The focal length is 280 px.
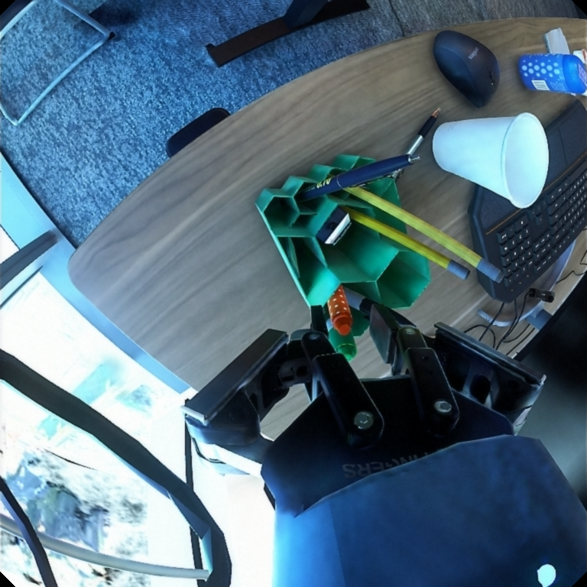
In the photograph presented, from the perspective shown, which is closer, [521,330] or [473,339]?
[473,339]

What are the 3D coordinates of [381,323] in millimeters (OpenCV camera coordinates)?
(48, 16, 146)

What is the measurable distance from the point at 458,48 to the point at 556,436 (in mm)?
502

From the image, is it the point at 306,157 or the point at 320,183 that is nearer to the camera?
the point at 320,183

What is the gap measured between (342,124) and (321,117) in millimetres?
22

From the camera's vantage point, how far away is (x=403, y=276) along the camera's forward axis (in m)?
0.248

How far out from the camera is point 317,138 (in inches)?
8.69

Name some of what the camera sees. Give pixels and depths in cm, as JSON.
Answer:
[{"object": "orange polka-dot marker", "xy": [338, 307], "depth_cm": 18.5}, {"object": "white cup", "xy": [496, 161], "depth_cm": 16.7}, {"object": "black computer mouse", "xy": [450, 46], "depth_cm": 17.1}, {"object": "blue bottle", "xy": [527, 82], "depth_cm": 21.1}, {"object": "yellow pencil", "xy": [475, 261], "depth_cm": 14.5}, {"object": "small block", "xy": [334, 235], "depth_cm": 19.1}]

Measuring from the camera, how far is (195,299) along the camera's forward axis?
26.5cm

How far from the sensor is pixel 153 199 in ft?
0.684

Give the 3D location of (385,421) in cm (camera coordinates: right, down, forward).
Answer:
(2.8, 3.9, 7.5)

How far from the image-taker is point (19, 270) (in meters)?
0.534

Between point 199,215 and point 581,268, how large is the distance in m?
1.015

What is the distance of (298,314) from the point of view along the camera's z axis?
0.307 meters

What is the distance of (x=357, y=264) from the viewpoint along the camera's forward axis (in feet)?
0.754

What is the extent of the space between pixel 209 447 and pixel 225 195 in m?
0.202

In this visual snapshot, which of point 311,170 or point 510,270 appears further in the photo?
point 510,270

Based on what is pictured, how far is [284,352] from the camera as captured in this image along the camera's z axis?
116 mm
